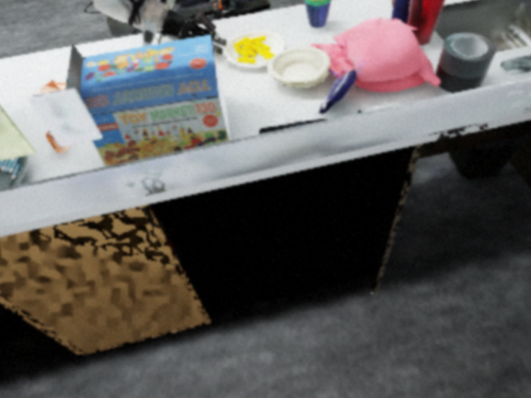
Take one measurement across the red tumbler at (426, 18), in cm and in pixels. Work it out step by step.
Physical size ≈ 7.4 cm
Edge pixels: (408, 16), (437, 20)
Size in pixels = √((437 - 408)² + (20 - 16)²) = 29 px
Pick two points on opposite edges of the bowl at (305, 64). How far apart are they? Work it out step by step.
Physical size ≈ 15.8 cm
Edge pixels: (267, 65), (328, 65)
Size in pixels = 328 - 267 = 61 px
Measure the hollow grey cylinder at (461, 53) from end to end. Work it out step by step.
Physical size ≈ 11.3 cm
Edge pixels: (442, 47), (490, 63)
Size in pixels = √((490 - 442)² + (63 - 47)²) = 51 px
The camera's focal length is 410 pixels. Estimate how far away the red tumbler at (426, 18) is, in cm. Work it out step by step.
Depth = focal length × physical size / size in pixels = 410 × 7.4 / 29 = 104.6 cm
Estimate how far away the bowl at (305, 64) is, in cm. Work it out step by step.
Depth = focal length × physical size / size in pixels = 410 × 15.8 / 61 = 106.2 cm
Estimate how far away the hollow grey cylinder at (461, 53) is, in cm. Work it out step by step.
Depth = focal length × physical size / size in pixels = 410 × 11.3 / 51 = 90.8 cm
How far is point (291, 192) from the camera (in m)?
1.007
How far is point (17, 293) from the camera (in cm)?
101.6
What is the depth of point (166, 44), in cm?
90.2
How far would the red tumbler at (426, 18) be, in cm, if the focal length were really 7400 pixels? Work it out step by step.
Depth = focal length × physical size / size in pixels = 7400 × 7.4 / 29 = 1888.3 cm
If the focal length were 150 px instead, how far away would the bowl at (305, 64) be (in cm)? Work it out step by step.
Depth = focal length × physical size / size in pixels = 150 × 15.8 / 61 = 38.9 cm
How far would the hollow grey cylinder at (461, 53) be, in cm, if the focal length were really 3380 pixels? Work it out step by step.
Depth = focal length × physical size / size in pixels = 3380 × 11.3 / 51 = 748.9 cm
